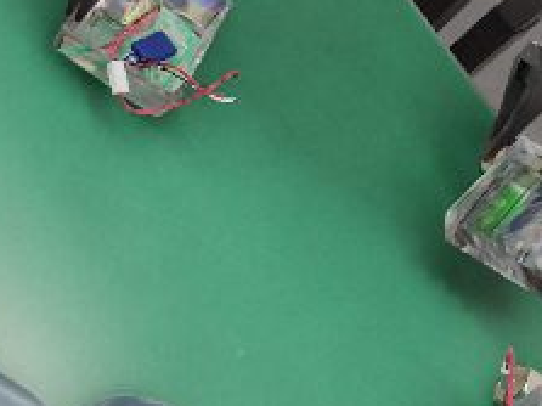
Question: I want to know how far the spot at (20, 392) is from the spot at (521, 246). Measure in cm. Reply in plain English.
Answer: Between the spot at (20, 392) and the spot at (521, 246), the distance is 30.9 cm.

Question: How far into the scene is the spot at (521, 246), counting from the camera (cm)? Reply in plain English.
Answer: Relative to the camera, the spot at (521, 246) sits at a depth of 48.0 cm.

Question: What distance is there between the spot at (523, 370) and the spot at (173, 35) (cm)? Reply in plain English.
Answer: The straight-line distance between the spot at (523, 370) and the spot at (173, 35) is 31.3 cm.

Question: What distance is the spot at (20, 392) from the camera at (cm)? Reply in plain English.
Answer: The picture puts the spot at (20, 392) at a depth of 33.9 cm.

